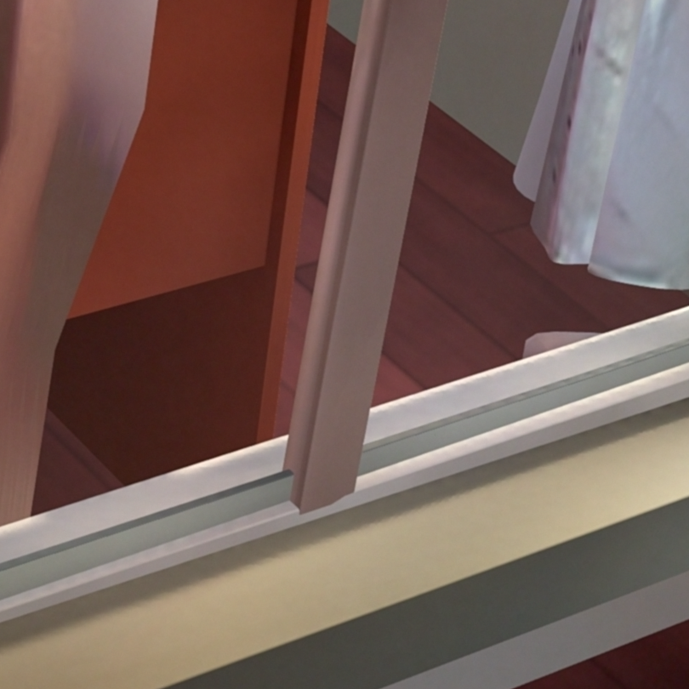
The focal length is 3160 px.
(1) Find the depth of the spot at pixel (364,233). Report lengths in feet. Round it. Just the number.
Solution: 8
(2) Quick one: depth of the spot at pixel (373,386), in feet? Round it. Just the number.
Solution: 8
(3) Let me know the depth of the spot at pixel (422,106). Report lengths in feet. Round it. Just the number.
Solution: 8
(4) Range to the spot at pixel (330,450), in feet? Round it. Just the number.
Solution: 8
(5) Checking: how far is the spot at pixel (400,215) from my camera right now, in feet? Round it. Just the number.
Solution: 8
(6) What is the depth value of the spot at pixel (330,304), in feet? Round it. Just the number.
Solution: 8
